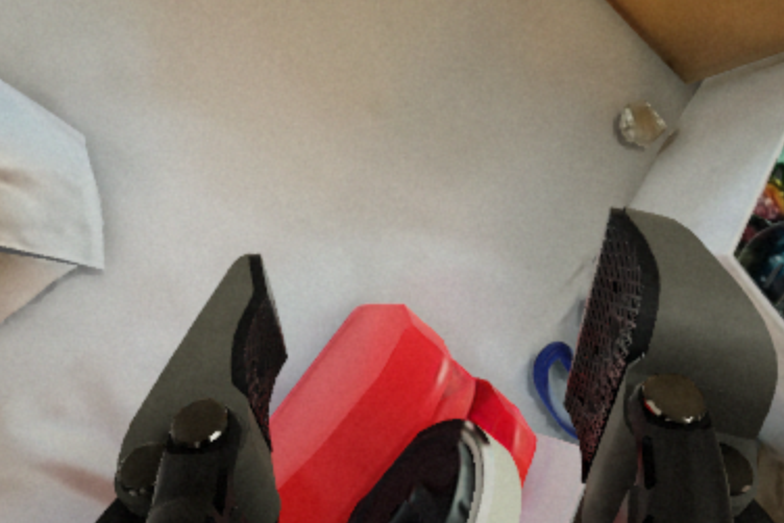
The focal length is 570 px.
Relative to the hand, does the crumpled white sheet at pixel [1, 169] fall on the left or right?
(1) right
(2) left
2

What's the distance between the gripper's fingertips and pixel [7, 84]?
(1) 0.191 m
(2) 0.390 m
(3) 0.094 m
(4) 0.796 m
1

How far is the crumpled white sheet at pixel [1, 169] from where the picture was taken?
(1) 0.099 m
(2) 0.047 m
(3) 0.206 m
(4) 0.428 m
3

